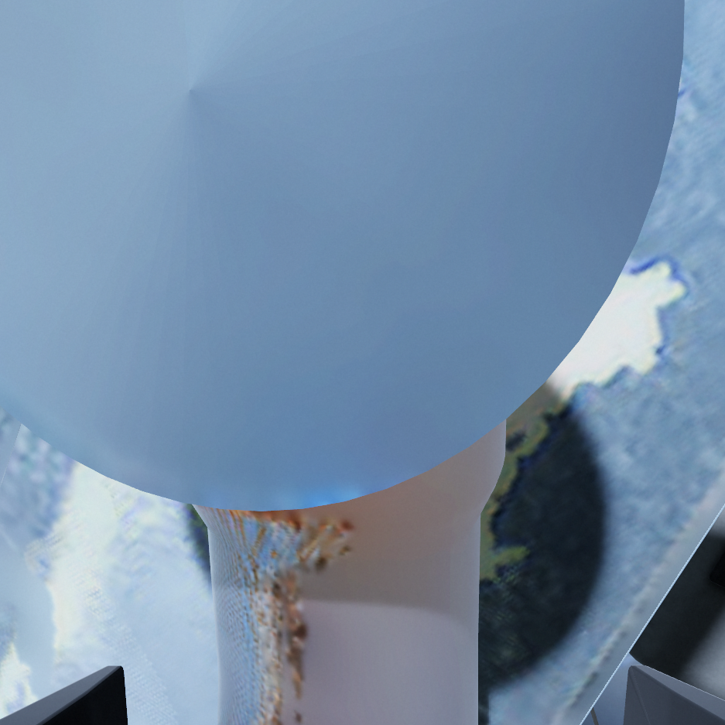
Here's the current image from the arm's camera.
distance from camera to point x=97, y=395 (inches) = 4.3
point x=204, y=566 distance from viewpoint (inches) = 8.8
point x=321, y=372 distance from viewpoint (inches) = 3.9
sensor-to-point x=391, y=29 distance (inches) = 3.4
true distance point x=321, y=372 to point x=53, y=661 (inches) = 8.2
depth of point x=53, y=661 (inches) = 9.9
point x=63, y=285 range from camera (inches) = 4.2
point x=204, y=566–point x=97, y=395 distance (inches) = 5.1
